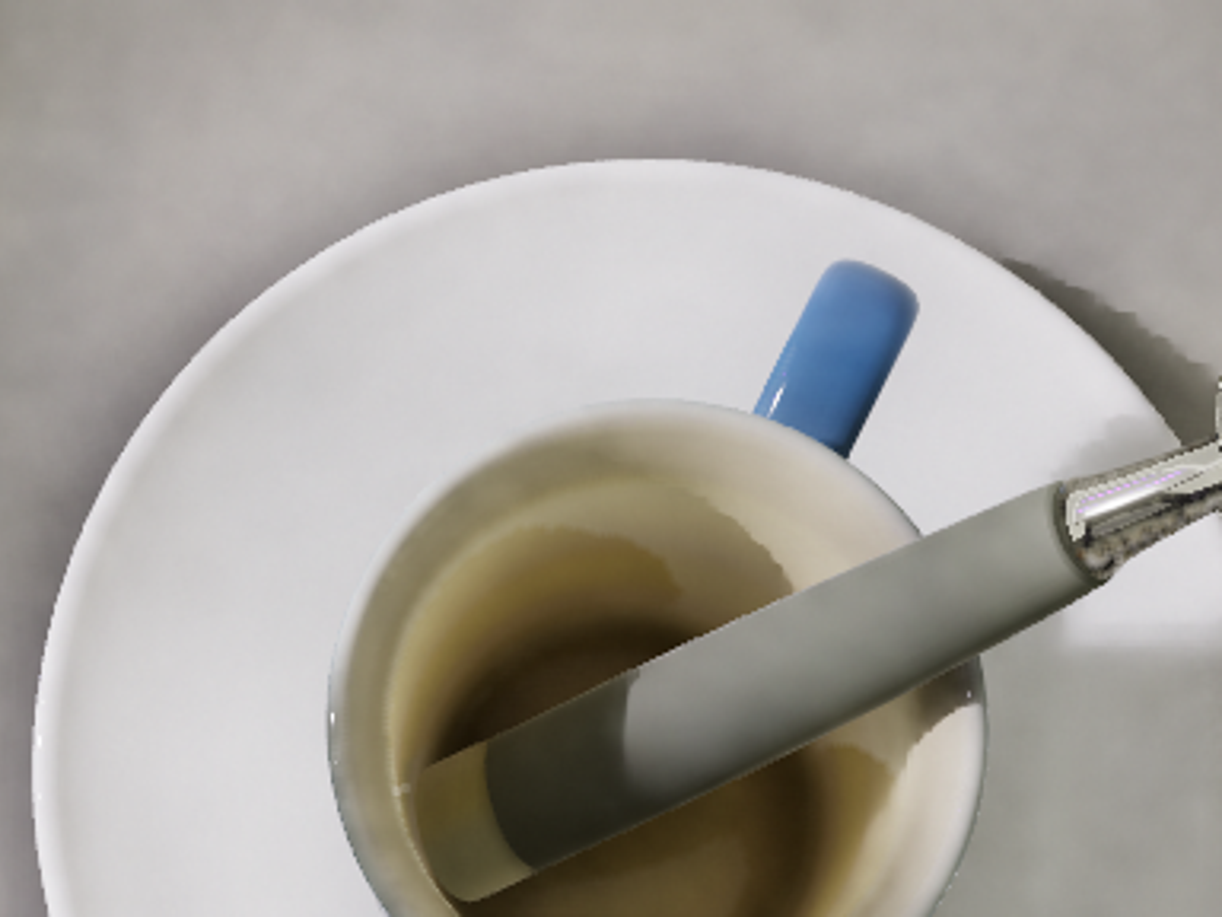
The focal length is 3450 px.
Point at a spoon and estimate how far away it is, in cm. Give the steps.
Location: (577, 746)
Edges: (808, 586), (870, 712)
Apparent size = √((870 - 808)² + (712 - 586)²) = 140 px
Actual size ≈ 1.3 cm
Depth = focal length × actual size / apparent size = 3450 × 1.3 / 140 = 32.0 cm
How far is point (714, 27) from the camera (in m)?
0.424
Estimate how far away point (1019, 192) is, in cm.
41.9
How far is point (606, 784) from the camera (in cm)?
35.3
